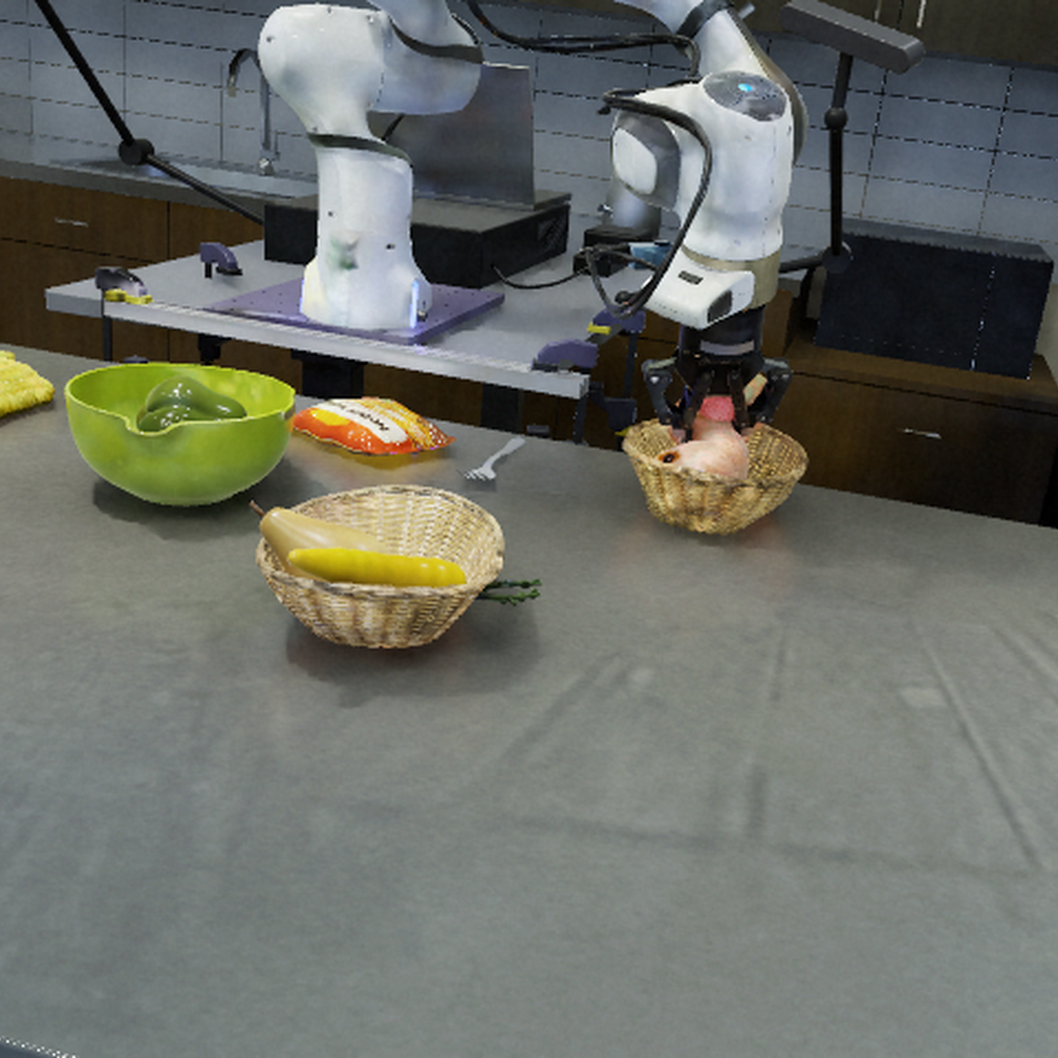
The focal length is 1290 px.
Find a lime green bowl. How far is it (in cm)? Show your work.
Pixel: (100, 435)
Opposite edges: (73, 434), (290, 434)
Span in pixels = 290 - 73 = 217 px
True span: about 16.9 cm
Distance = focal length * true span / span in pixels = 1290 * 16.9 / 217 = 100.5 cm
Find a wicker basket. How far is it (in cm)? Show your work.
Pixel: (684, 492)
Opposite edges: (637, 474), (795, 483)
Span in pixels = sqrt((795 - 637)^2 + (483 - 474)^2) = 158 px
True span: about 14.5 cm
Distance = focal length * true span / span in pixels = 1290 * 14.5 / 158 = 118.4 cm
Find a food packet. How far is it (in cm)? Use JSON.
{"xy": [400, 430], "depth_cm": 128.4}
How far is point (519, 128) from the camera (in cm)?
209.8
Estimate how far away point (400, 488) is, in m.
1.010
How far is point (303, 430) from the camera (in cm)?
130.2
